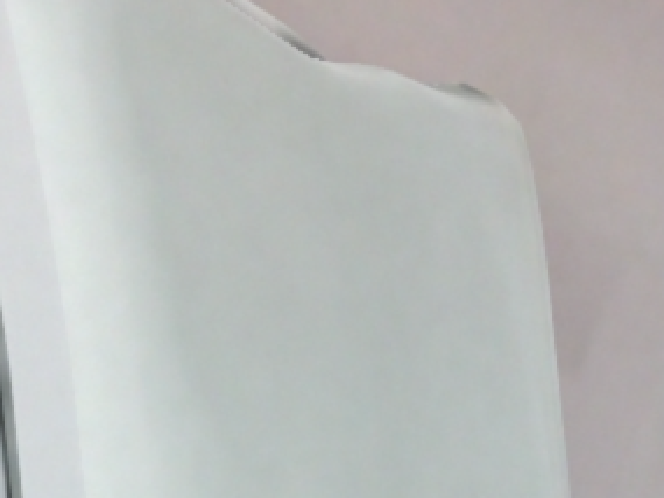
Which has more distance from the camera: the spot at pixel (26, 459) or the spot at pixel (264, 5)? The spot at pixel (264, 5).
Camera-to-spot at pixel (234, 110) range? 10.4 centimetres.
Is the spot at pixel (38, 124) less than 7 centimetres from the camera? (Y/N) N.
